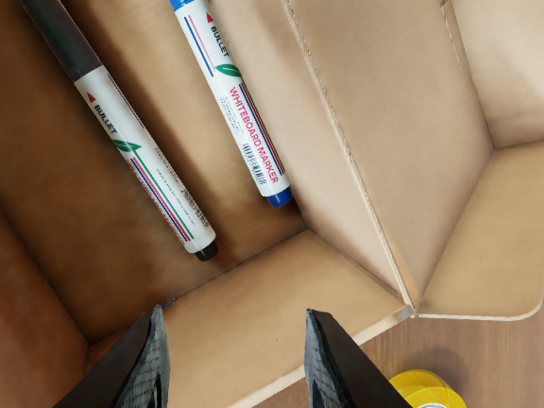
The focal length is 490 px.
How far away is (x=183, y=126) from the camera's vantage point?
9.25 inches

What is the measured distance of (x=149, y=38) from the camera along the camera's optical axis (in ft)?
0.730

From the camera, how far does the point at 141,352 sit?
0.077m

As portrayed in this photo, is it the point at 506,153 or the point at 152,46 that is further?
the point at 506,153

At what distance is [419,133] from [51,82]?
0.160 metres

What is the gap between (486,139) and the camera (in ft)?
0.849

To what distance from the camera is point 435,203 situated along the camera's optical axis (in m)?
0.202

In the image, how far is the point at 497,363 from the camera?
0.322 m

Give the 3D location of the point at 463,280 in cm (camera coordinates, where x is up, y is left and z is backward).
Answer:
(-2.7, -6.9, -18.3)

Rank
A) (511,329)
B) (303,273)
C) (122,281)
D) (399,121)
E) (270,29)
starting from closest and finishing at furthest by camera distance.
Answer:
(270,29) → (399,121) → (303,273) → (122,281) → (511,329)

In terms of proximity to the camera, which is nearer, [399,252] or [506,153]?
[399,252]

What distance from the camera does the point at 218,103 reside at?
22.7 cm

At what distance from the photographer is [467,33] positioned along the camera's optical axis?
0.243 m

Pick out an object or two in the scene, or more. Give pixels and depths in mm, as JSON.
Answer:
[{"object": "white marker", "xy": [250, 128], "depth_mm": 227}]

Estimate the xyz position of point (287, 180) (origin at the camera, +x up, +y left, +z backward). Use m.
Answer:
(0.011, -0.007, -0.239)

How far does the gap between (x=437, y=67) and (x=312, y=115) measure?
8.5 cm

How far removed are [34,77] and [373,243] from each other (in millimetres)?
161

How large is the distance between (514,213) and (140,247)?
16.9 cm
